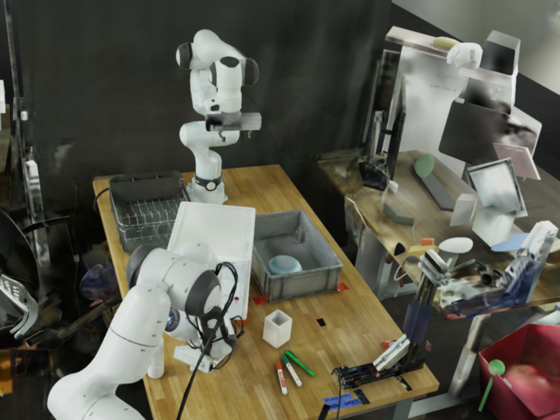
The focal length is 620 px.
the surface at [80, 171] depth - 2.88 m
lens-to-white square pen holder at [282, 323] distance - 2.11 m
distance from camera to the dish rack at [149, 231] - 2.41 m
